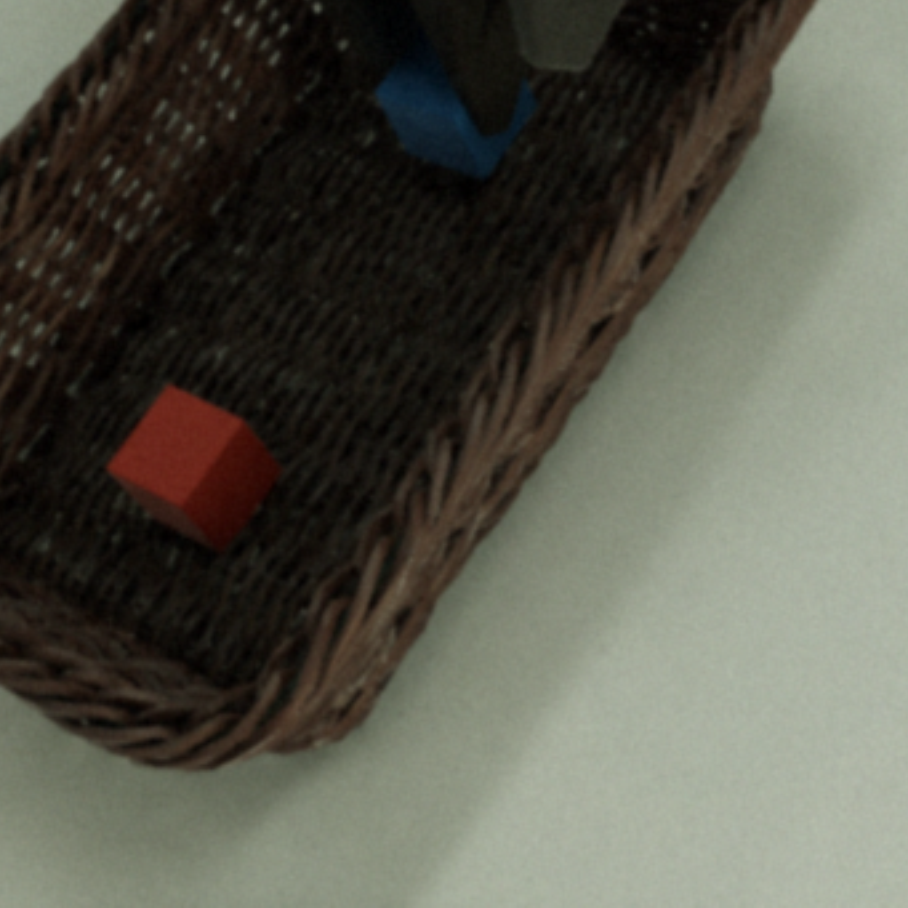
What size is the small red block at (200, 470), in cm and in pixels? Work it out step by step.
Actual span ≈ 3.9 cm
Opposite edges: (138, 425), (254, 510)
Span in the image = sqrt((254 - 138)^2 + (510 - 425)^2) = 144 px
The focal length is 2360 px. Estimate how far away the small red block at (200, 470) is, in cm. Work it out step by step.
Depth = focal length * actual span / span in the image = 2360 * 3.9 / 144 = 63.9 cm
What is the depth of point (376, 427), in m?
0.65
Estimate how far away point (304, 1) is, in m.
0.73
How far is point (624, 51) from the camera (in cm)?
71.3
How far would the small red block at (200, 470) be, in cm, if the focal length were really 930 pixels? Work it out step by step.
Depth = focal length * actual span / span in the image = 930 * 3.9 / 144 = 25.2 cm
